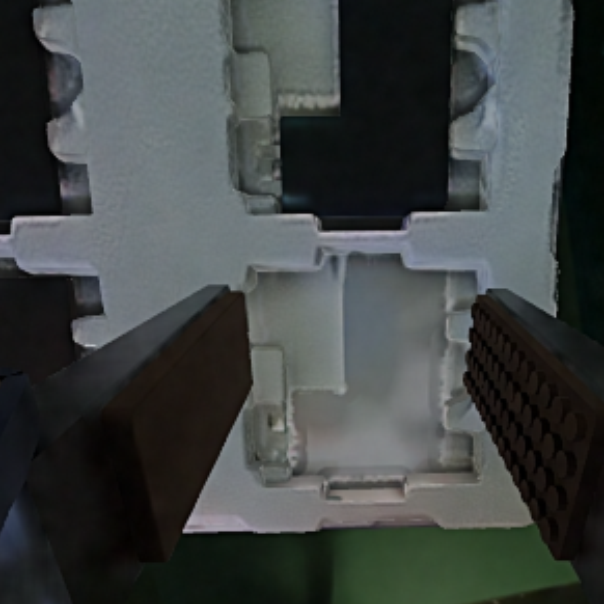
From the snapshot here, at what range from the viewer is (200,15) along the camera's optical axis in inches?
7.41

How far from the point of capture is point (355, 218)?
185 mm

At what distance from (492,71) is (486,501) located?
0.153 m

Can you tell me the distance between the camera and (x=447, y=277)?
7.05 inches

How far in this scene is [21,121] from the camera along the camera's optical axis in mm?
198

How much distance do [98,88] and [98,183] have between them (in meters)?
0.030

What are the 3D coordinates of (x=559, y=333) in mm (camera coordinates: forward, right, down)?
(65, 37, 5)

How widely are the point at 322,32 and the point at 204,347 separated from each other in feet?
0.505

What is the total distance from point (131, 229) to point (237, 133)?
5.0 centimetres

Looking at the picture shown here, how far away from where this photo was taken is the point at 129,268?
0.186 metres

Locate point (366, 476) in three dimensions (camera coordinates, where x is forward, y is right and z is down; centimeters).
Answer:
(17.7, 2.7, 7.2)

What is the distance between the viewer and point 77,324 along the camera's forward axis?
189 mm

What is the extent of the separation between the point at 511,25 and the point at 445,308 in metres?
0.092

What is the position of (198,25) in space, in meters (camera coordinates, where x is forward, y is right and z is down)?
(0.188, -0.030, -0.082)

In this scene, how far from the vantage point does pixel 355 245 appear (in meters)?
0.177

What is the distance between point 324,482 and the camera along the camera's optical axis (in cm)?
17.5

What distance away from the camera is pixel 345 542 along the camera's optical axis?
27.0cm
